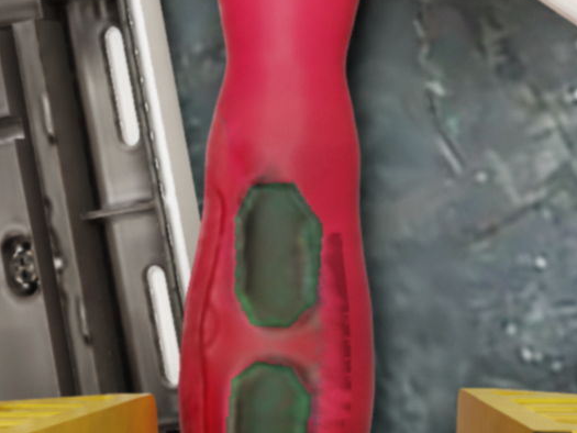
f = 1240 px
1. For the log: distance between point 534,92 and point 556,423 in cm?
Roughly 7.3 cm in a straight line.
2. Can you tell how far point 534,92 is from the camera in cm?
Maybe 18.5 cm.
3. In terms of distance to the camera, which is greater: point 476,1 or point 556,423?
Farther: point 476,1
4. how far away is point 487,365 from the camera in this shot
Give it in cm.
About 19.1 cm from the camera.
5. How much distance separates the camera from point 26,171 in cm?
Estimated at 20.1 cm.
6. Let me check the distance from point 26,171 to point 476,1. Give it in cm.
It comes to 7.6 cm.
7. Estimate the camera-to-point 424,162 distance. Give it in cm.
19.2 cm.
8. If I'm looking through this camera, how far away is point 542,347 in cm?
Estimated at 18.7 cm.
